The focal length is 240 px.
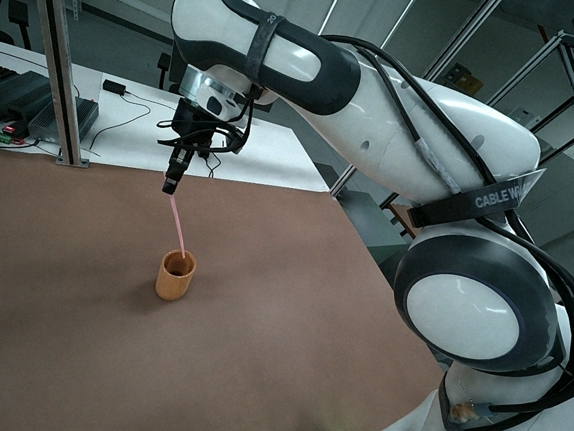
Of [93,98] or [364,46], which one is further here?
[93,98]

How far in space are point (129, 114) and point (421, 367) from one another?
5.380 feet

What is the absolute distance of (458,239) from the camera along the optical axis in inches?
7.40

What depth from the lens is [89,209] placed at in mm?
705

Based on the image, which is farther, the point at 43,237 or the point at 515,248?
the point at 43,237

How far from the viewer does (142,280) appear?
645 mm

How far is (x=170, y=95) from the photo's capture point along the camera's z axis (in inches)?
53.88

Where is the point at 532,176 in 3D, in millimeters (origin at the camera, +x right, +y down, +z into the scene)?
(190, -30, 182)

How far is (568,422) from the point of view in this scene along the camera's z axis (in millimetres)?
189

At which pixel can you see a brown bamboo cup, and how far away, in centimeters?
[182,269], 66.9 centimeters

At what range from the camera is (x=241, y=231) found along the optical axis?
92.7 cm

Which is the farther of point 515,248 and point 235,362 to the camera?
point 235,362

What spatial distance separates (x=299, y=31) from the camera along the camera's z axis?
0.221 meters

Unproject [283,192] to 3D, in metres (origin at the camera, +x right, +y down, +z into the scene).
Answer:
(-0.016, -0.123, 1.240)

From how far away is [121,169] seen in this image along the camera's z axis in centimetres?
85.5

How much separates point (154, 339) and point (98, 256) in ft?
0.905

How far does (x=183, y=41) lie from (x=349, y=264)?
3.350ft

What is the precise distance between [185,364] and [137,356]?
10.8 centimetres
